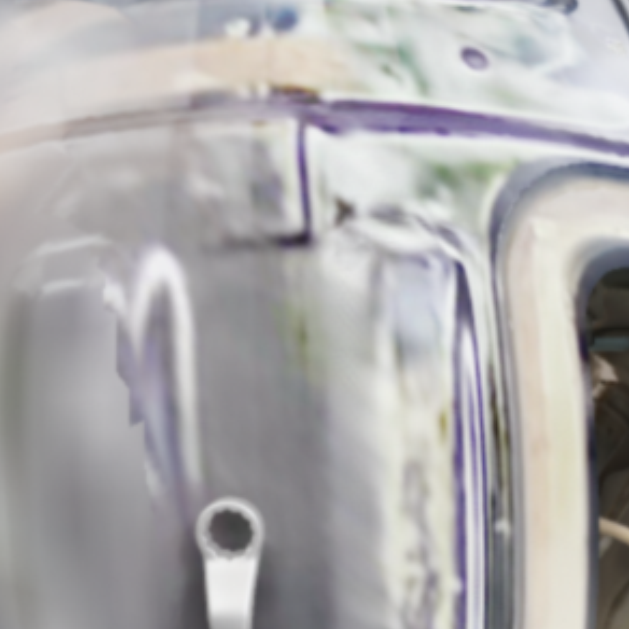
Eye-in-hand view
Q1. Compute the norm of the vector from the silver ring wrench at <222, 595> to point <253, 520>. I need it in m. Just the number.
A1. 0.022

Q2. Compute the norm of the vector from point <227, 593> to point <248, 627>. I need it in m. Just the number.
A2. 0.011

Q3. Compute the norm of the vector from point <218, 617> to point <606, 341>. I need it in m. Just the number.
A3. 0.310

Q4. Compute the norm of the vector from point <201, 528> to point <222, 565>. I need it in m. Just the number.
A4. 0.012

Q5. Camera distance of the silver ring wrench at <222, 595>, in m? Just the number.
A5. 0.116

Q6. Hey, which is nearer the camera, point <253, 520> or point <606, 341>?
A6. point <253, 520>

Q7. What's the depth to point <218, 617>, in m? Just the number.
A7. 0.112

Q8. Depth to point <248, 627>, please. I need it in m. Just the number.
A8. 0.112

